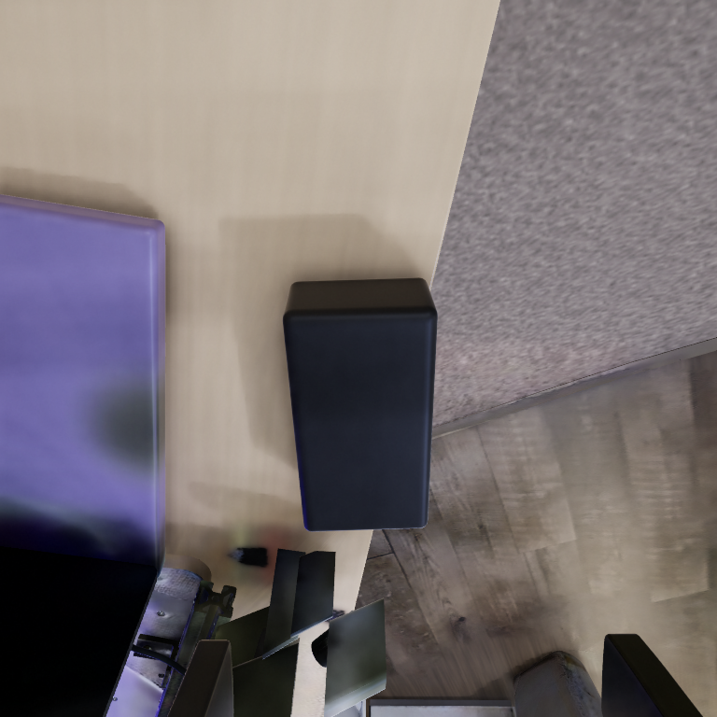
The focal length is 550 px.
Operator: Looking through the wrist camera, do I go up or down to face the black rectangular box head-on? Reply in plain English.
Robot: Per the wrist feed, pointing the jaws at the black rectangular box needs a move up.
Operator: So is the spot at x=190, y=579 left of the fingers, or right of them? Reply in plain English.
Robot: With the gripper as reference, the spot at x=190, y=579 sits to the left.
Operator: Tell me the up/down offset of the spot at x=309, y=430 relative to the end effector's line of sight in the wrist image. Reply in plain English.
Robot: For the arm to point straight at the spot at x=309, y=430, its up/down shift in the gripper's own frame is 1.2 cm up.
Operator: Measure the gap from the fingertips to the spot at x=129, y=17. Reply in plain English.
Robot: From the end effector fingertips to the spot at x=129, y=17 it is 27.0 cm.
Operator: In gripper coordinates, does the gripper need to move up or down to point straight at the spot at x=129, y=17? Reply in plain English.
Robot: To aim directly at the spot at x=129, y=17, the end effector must shift, in its own frame, up.
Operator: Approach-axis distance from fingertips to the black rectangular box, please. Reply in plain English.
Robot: Measured along the approach axis, the fingertips are short of the black rectangular box by 15.6 cm.
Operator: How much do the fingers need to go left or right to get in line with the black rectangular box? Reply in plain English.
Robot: The lateral shift required before the jaws line up with the black rectangular box is 0.8 cm left.
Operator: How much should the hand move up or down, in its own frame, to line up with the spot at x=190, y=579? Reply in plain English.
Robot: For the arm to point straight at the spot at x=190, y=579, its up/down shift in the gripper frame is 12.4 cm down.
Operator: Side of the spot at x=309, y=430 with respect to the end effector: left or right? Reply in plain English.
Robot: With respect to the fingers, the spot at x=309, y=430 is located on the left.
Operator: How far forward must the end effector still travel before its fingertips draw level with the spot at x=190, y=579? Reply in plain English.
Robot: The axial distance from the jaws to the spot at x=190, y=579 is 24.5 cm.
